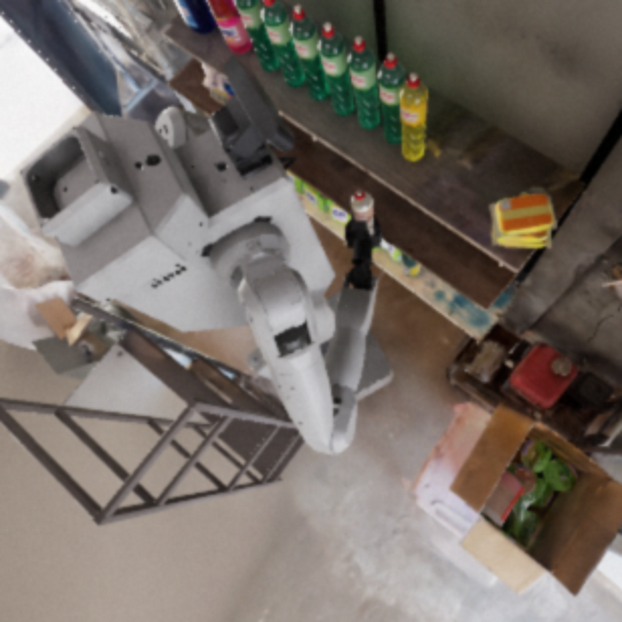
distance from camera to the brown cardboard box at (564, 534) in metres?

1.14

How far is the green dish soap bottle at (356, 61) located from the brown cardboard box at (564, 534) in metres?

1.49

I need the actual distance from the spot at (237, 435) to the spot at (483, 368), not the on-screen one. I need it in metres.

1.27

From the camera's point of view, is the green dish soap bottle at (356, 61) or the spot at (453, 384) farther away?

spot at (453, 384)

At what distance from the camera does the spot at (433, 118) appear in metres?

1.13

